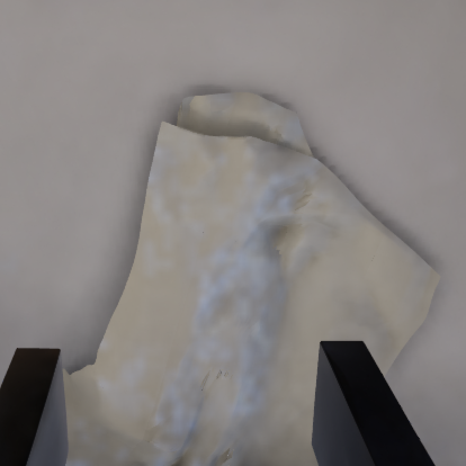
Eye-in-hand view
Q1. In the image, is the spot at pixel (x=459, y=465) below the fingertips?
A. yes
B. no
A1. A

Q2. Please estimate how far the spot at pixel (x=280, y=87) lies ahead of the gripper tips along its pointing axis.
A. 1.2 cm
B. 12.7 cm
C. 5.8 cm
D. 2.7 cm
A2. B

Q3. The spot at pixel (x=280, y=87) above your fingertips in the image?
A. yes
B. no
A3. A

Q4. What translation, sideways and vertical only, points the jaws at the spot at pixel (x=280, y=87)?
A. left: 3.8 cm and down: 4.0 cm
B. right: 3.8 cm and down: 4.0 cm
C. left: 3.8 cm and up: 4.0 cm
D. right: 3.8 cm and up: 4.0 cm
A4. D

